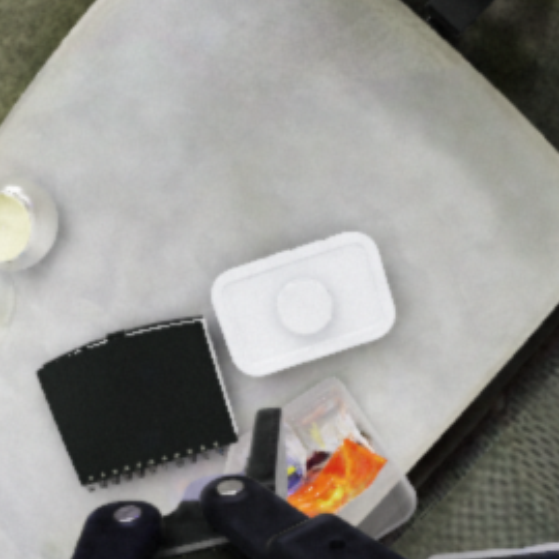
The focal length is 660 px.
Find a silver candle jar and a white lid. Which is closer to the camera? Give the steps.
Silver candle jar: at (11, 228), depth: about 53.4 cm
White lid: at (261, 336), depth: about 60.9 cm
Depths: 53.4 < 60.9
Answer: silver candle jar
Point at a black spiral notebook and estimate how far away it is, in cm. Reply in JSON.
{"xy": [119, 386], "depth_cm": 61.6}
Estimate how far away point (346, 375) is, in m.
0.668
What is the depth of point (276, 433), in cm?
14.3
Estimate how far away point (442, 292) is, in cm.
65.5
